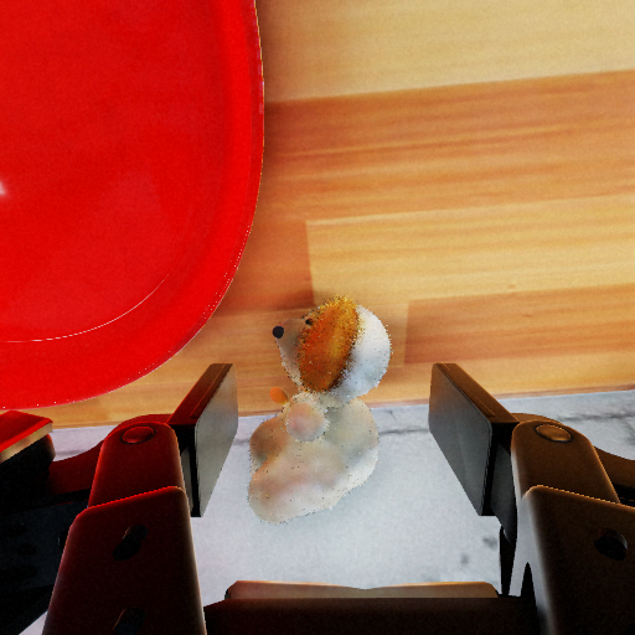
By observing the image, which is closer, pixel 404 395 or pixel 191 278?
pixel 191 278

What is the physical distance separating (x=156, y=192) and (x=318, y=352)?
0.196 ft

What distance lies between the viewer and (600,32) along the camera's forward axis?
0.265ft

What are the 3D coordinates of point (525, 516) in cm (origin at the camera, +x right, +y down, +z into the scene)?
(2.6, 2.5, 4.5)

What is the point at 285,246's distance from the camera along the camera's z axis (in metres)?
0.109

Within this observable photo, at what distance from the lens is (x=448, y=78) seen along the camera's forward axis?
0.280 ft

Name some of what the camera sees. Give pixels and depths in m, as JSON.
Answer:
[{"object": "white plush animal", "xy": [328, 349], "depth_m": 0.087}]

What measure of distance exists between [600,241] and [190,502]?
0.132 metres

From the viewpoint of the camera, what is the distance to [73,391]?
11.6cm

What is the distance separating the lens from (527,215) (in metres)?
0.105

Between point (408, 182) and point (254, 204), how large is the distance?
0.044 m

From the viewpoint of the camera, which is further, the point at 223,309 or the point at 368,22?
the point at 223,309

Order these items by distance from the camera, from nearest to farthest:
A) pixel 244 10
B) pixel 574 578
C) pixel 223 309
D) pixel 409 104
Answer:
pixel 574 578
pixel 244 10
pixel 409 104
pixel 223 309

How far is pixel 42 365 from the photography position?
0.405 ft

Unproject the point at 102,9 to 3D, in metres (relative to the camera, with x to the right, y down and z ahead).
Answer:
(-0.044, -0.063, 0.074)

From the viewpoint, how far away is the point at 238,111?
0.255ft

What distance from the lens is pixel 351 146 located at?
93 mm

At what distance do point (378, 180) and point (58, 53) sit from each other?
0.252ft
